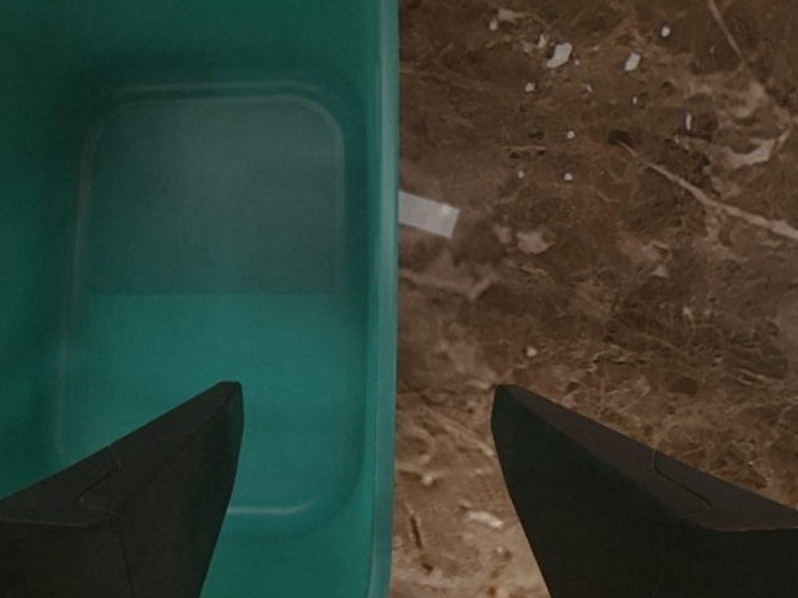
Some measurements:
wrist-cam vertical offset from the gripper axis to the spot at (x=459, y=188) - 25 millimetres up
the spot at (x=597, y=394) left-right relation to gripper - right
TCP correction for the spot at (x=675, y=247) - 152 millimetres right; 0 millimetres up
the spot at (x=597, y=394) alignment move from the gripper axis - 114 millimetres right; 62 millimetres down
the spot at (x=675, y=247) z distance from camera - 244 millimetres
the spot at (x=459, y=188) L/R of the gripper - right
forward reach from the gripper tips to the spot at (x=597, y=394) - 117 millimetres
